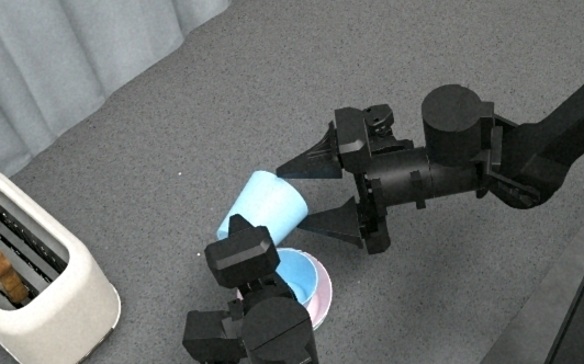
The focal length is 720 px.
nearer the camera, the point at 226,116 or the bread slice at 2,275 = the bread slice at 2,275
true distance the point at 226,116 to the bread slice at 2,275 = 17.2 inches
the point at 312,80 observed depth = 43.8 inches
the point at 312,80 → the point at 131,111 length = 11.0 inches
the point at 581,247 range from camera = 73.2 inches
Euclidean the point at 581,247–the point at 149,102 = 50.1 inches
nearest pick (the point at 131,111, the point at 414,182) = the point at 414,182
